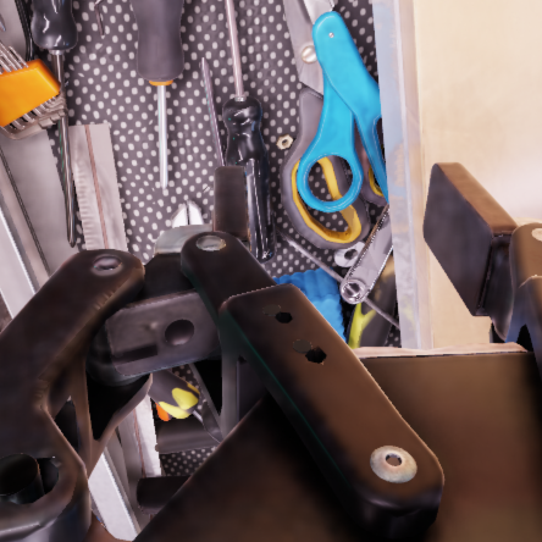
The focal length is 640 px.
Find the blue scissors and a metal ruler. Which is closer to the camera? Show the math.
Blue scissors: pixel (338, 55), depth ≈ 31.5 cm
Metal ruler: pixel (95, 228), depth ≈ 36.5 cm
Compare the depths: 31.5 < 36.5
Closer to the camera: blue scissors
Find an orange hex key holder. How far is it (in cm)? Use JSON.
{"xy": [37, 79], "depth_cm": 30.9}
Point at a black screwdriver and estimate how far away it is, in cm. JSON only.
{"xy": [245, 132], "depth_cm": 32.8}
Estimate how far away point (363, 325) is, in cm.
39.1
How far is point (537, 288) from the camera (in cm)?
9.7
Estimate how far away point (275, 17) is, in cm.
32.4
